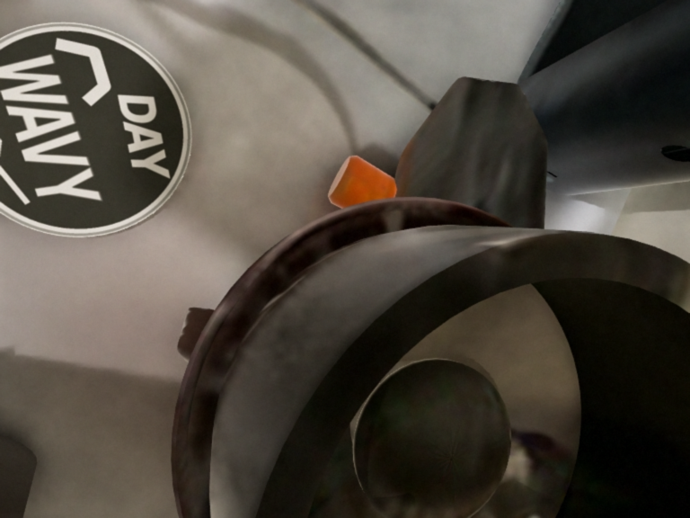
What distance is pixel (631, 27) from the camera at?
0.142m

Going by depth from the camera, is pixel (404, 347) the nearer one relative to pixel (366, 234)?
yes

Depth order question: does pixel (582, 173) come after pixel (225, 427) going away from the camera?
yes

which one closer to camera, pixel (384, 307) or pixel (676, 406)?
pixel (384, 307)

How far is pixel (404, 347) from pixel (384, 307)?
0.006m

